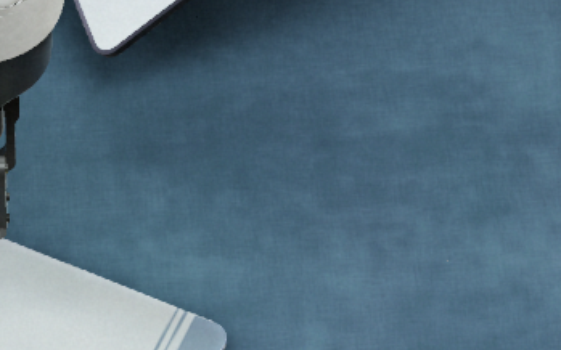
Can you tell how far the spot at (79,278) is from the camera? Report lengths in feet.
6.7
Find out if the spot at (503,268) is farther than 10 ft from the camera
nope
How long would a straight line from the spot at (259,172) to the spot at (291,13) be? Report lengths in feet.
0.4
